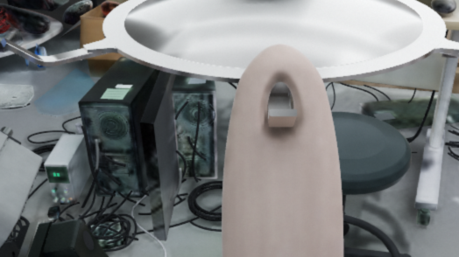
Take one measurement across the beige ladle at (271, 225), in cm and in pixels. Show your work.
Actual size ≈ 2.3 cm
Edges: (221, 225), (343, 225)
Size in pixels = 343 - 221 = 122 px
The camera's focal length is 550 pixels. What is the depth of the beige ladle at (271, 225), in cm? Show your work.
Depth = focal length × actual size / size in pixels = 550 × 2.3 / 122 = 10.4 cm
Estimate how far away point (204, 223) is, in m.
1.719
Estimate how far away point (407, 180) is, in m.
1.909
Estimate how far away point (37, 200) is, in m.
1.831
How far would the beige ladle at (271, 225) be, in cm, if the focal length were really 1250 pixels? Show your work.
Depth = focal length × actual size / size in pixels = 1250 × 2.3 / 122 = 23.6 cm
